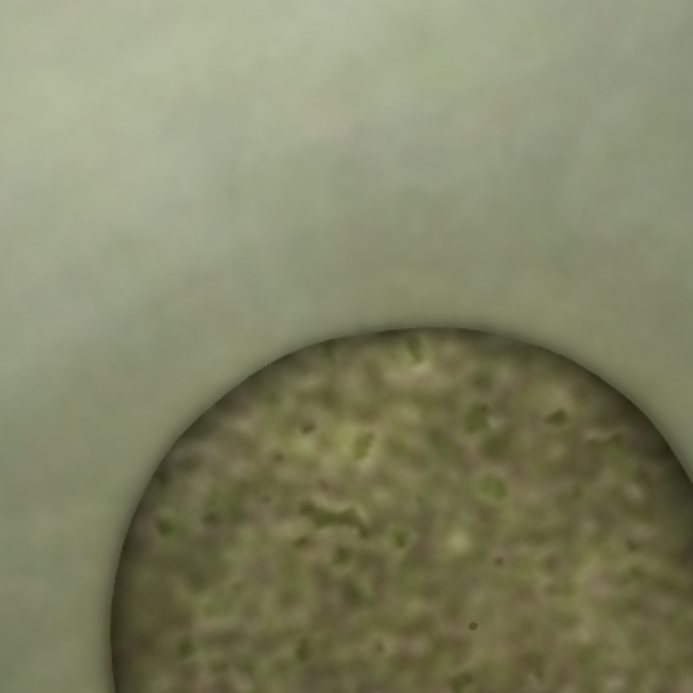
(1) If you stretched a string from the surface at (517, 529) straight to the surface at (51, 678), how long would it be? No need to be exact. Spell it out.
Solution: five centimetres
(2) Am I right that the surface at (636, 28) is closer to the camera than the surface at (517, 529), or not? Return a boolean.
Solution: true
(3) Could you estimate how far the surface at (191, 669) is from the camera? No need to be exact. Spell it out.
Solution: fourteen centimetres
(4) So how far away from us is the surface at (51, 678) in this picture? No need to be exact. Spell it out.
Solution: twelve centimetres
